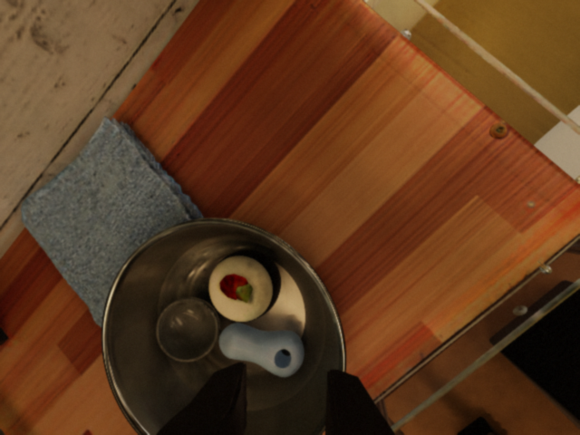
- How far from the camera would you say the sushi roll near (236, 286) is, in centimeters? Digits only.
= 12.8
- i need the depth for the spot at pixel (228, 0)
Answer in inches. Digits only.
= 6.3
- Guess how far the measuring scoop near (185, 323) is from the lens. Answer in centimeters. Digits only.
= 16.3
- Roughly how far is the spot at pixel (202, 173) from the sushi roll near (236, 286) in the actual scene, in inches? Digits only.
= 3.1
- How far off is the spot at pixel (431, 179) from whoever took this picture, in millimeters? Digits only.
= 142
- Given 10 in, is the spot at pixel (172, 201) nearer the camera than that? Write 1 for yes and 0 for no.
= 1
